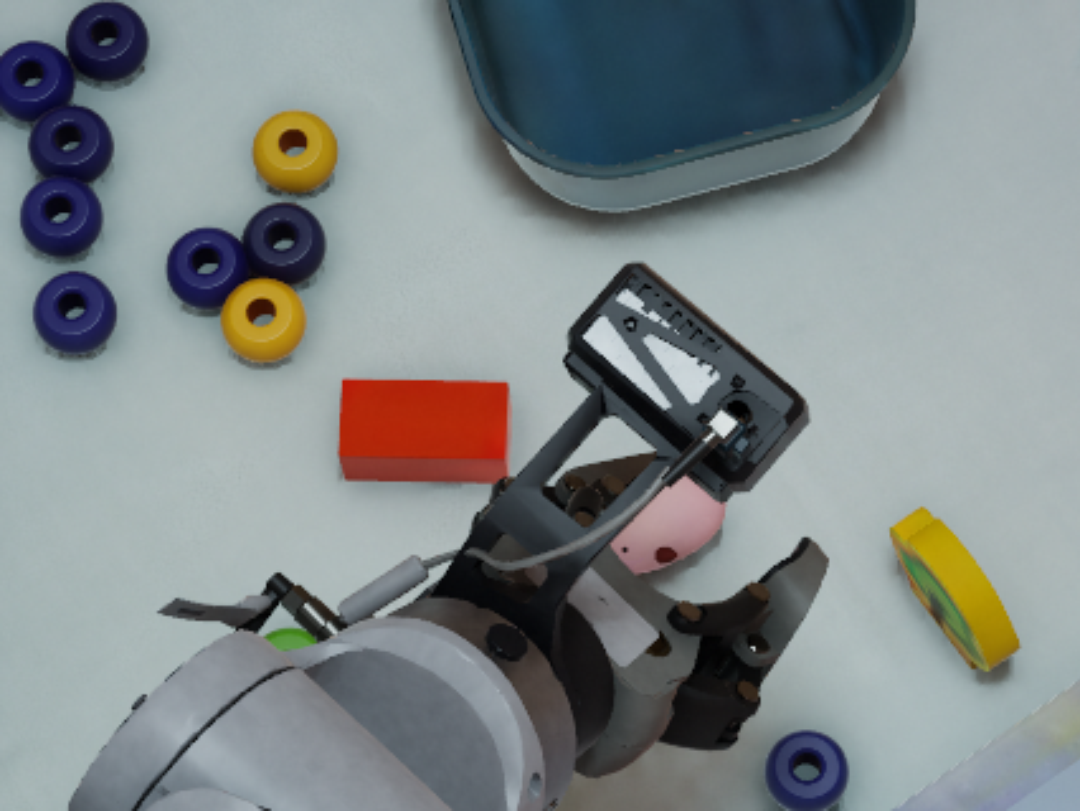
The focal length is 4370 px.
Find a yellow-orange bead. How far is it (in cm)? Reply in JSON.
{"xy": [244, 343], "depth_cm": 157.6}
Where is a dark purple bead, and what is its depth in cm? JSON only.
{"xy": [302, 259], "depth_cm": 158.5}
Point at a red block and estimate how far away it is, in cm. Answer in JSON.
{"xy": [394, 447], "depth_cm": 155.0}
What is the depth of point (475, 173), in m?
1.614
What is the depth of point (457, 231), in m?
1.607
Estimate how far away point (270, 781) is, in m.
1.160
